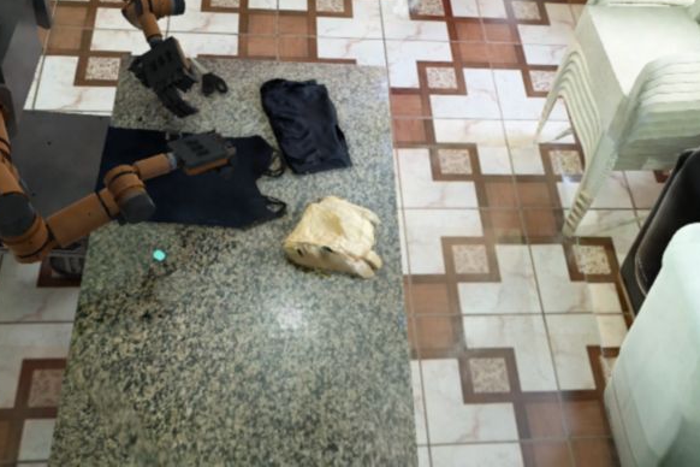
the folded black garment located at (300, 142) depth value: 2.96 m
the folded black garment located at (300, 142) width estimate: 0.22 m
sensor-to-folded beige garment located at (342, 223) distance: 2.75 m
